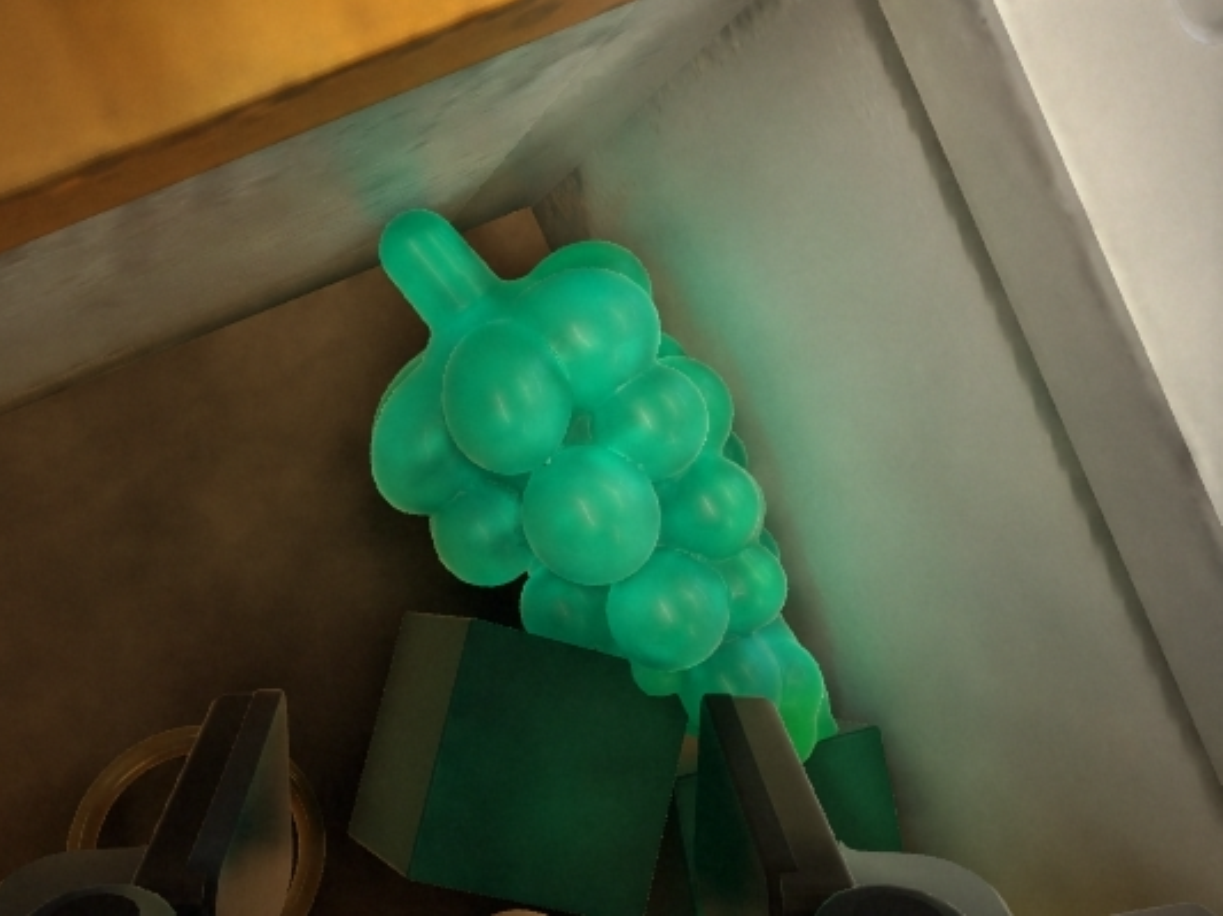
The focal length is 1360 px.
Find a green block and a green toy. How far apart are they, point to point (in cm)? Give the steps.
Green block: at (485, 804), depth ≈ 15.1 cm
Green toy: at (544, 451), depth ≈ 14.4 cm
Difference in the image plane ≈ 4.0 cm
Depth difference = 15.1 - 14.4 = 0.7 cm
Distance = sqrt(difference in the image plane^2 + depth difference^2) = sqrt(4.0^2 + 0.7^2) = 4.1 cm
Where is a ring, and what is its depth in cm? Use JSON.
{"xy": [177, 740], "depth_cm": 16.4}
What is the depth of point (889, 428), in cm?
13.7
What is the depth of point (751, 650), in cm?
15.7
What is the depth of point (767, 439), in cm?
16.4
